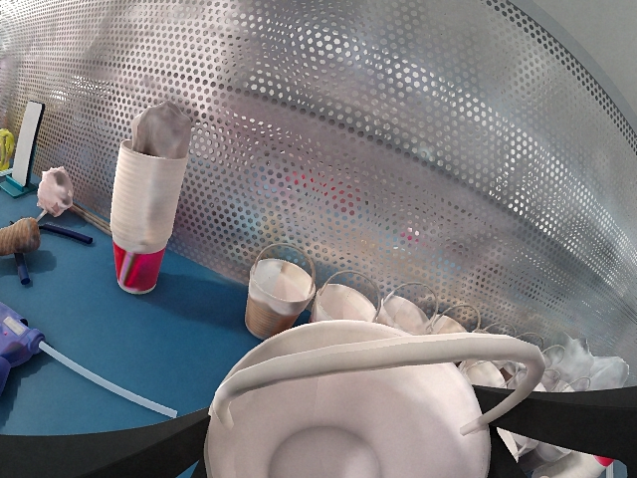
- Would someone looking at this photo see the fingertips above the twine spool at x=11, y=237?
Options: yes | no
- no
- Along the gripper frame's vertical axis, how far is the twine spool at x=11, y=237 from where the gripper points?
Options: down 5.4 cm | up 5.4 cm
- up 5.4 cm
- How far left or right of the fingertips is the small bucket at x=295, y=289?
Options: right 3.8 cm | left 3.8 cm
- left 3.8 cm
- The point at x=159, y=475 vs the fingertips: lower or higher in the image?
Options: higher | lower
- lower
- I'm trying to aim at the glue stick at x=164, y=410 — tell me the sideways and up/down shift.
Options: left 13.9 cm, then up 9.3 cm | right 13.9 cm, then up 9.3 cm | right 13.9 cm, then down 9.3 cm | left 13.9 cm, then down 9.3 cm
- left 13.9 cm, then down 9.3 cm
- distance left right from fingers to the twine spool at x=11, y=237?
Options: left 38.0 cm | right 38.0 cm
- left 38.0 cm
